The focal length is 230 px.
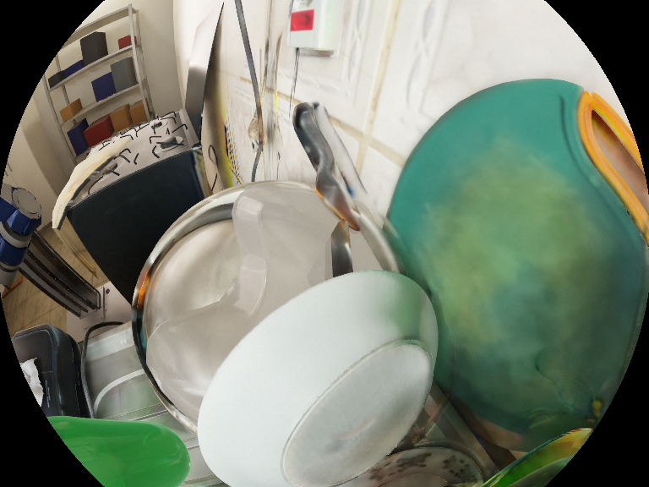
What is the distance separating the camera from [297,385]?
98 mm

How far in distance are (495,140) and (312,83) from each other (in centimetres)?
20.7

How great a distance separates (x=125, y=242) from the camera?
55.2 cm

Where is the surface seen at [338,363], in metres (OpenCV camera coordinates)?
(0.007, 0.064, 0.108)

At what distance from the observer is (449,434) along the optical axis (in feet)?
0.58

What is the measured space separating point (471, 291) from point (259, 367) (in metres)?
0.16

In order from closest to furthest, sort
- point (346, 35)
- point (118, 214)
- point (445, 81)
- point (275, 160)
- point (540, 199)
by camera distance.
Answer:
point (540, 199)
point (445, 81)
point (346, 35)
point (275, 160)
point (118, 214)

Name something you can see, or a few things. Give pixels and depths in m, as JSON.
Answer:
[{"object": "round metal pan", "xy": [220, 212], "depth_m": 0.219}]

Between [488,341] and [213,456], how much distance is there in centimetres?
22.0

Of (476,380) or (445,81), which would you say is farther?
(476,380)

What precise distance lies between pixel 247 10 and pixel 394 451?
0.70 m

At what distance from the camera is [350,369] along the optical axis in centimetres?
10.6

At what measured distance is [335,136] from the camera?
23.0cm

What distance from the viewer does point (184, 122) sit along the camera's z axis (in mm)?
661

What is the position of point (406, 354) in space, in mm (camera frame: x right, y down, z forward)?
(56, 75, 133)

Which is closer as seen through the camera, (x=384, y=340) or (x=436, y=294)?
(x=384, y=340)

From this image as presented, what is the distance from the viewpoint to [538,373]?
3.87 inches

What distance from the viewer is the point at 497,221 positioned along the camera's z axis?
0.12 metres
